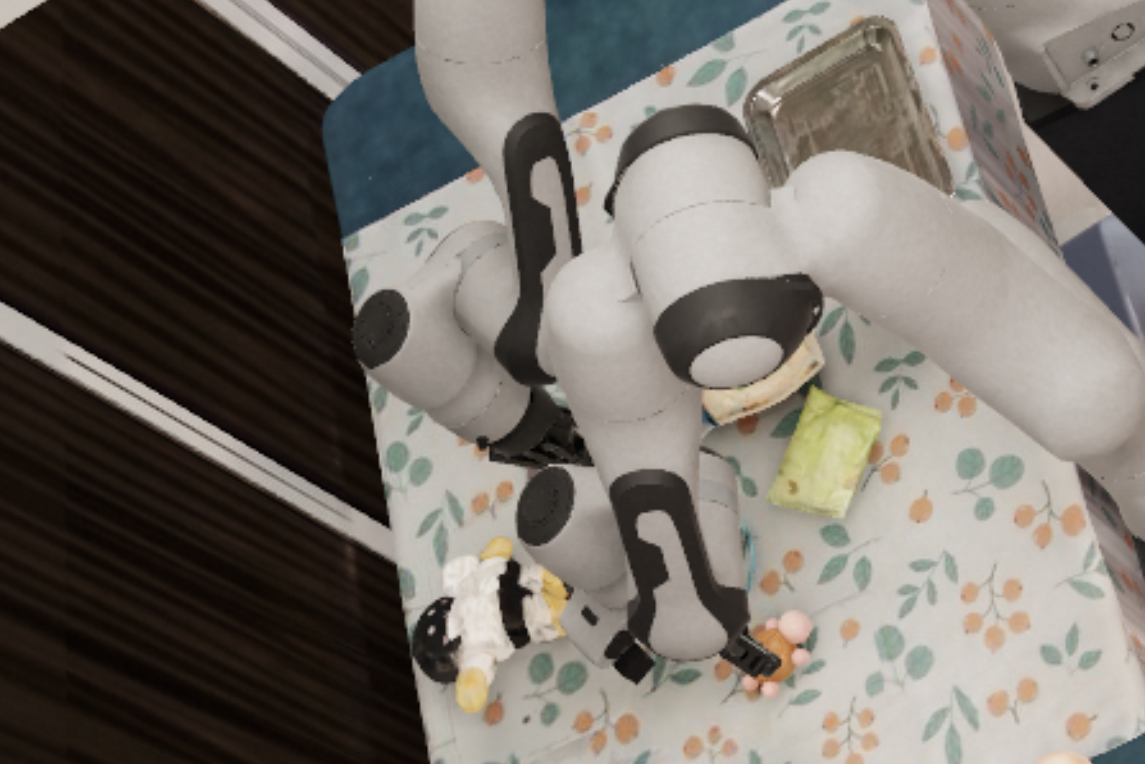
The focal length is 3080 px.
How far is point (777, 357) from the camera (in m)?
2.176
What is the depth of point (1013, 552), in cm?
275.7
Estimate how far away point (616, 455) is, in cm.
233.7
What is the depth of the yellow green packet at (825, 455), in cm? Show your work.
True span ≈ 11.1 cm
Edges: (804, 511), (847, 402)
Span in the image = sqrt((847 - 804)^2 + (511 - 402)^2) = 117 px
Depth = focal length * true span / span in the image = 3080 * 11.1 / 117 = 292.2 cm
